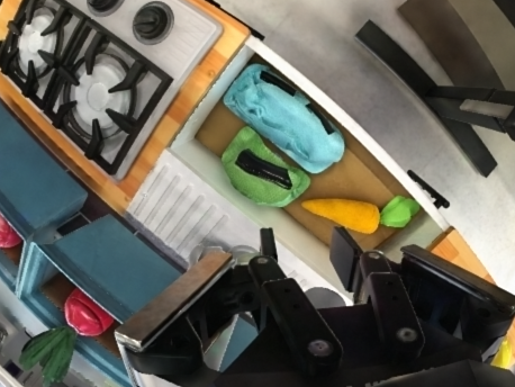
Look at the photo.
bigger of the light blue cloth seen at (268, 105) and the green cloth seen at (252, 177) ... The light blue cloth
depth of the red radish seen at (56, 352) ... 21.0 cm
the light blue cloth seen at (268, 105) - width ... 7.0 cm
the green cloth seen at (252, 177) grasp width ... 6.8 cm
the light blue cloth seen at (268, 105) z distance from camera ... 35.6 cm
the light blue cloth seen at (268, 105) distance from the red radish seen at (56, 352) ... 35.3 cm
